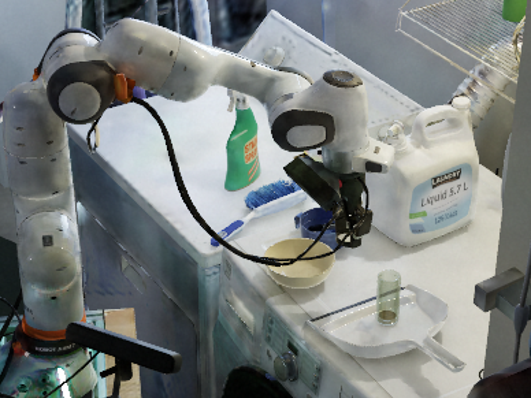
What is the depth value of the white dustpan? A rough figure will do. Answer in a sentence.
=> The depth is 8 ft.
Distance of the translucent cylindrical container from the lens? A rough figure will do. Tell me briefly.
=> Estimated at 8 ft.
